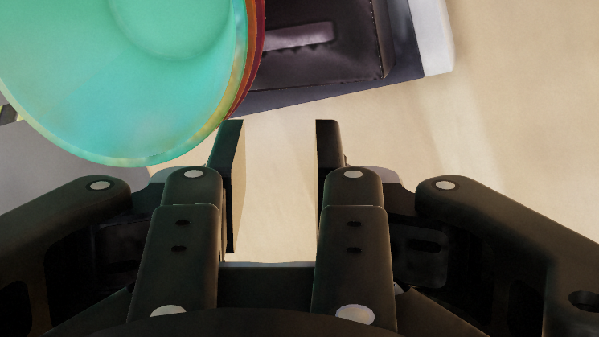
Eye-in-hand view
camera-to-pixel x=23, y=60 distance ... 303 millimetres
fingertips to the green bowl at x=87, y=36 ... 88 millimetres left, 4 millimetres up, 130 millimetres forward
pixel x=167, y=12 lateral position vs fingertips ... 53 millimetres left
